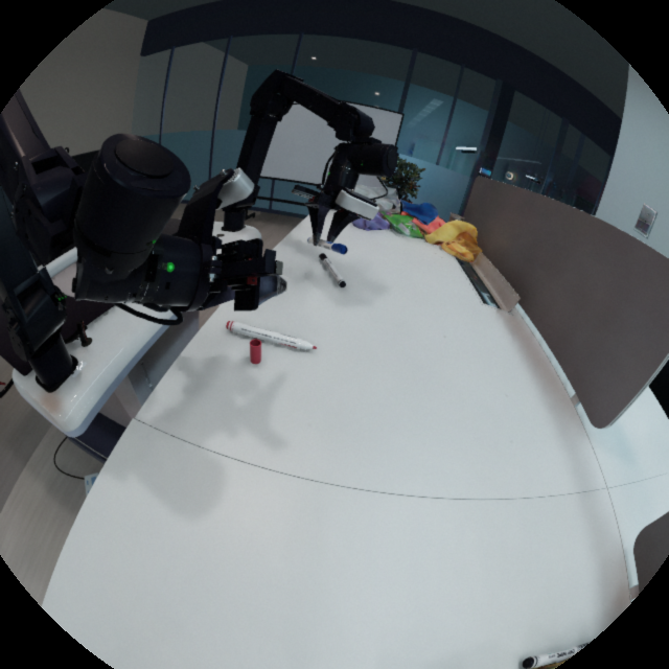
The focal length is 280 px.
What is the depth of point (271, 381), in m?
0.329
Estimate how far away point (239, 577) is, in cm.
15.2
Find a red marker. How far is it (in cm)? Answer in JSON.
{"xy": [267, 337], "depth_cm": 37.3}
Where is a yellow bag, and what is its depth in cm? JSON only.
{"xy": [465, 244], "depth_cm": 93.6}
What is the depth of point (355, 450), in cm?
27.6
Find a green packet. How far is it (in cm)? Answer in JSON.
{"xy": [404, 226], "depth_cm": 94.2}
